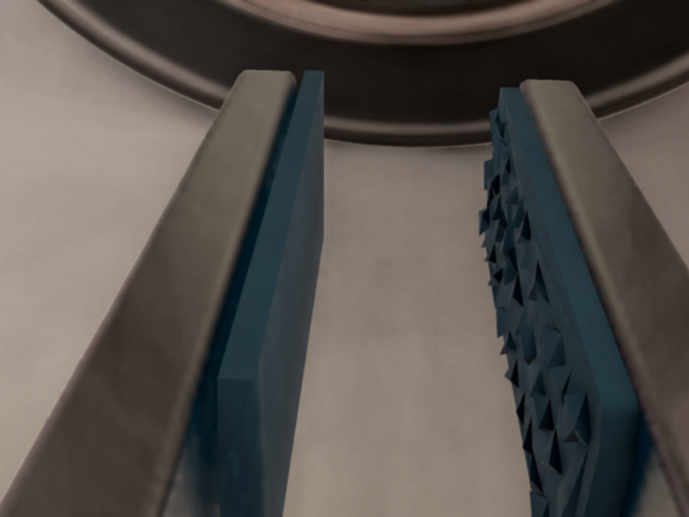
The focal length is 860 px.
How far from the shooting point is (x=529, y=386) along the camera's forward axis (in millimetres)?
67

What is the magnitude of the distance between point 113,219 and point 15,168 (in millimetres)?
23

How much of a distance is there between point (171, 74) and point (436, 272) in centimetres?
5.8

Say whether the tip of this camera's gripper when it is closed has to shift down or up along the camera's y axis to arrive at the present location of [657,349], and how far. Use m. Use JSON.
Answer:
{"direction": "down", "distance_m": 0.016}

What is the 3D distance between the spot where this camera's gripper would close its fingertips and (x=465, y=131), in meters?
0.07

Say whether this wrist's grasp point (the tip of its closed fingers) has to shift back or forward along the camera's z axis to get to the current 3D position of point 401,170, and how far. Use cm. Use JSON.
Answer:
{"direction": "forward", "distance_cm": 6.5}

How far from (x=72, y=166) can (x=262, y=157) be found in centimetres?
10.1

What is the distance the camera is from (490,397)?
141mm

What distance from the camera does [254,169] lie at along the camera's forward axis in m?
0.07

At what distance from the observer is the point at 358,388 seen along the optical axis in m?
0.14

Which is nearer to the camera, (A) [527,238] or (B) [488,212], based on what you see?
(A) [527,238]

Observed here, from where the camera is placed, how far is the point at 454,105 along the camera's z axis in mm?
164

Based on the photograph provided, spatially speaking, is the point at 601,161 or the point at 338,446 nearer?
the point at 601,161

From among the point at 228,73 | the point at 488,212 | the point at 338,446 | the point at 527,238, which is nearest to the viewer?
the point at 527,238

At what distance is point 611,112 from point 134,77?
92mm

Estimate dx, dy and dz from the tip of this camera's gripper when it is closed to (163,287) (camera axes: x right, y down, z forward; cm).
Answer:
(-1.8, 1.3, -4.1)

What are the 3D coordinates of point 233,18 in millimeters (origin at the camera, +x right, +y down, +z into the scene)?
(-21, -46, 165)

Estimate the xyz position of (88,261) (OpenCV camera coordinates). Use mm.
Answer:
(-45, 0, 153)

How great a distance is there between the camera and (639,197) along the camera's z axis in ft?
0.22

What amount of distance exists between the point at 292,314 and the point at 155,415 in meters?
0.02

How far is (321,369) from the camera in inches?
5.63

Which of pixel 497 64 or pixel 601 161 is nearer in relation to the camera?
pixel 601 161

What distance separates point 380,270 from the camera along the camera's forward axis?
0.497 feet

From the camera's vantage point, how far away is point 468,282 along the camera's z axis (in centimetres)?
15.0

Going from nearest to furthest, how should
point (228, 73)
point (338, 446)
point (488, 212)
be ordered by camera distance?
point (488, 212)
point (338, 446)
point (228, 73)

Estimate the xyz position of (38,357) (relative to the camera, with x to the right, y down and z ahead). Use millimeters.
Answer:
(-51, 17, 145)
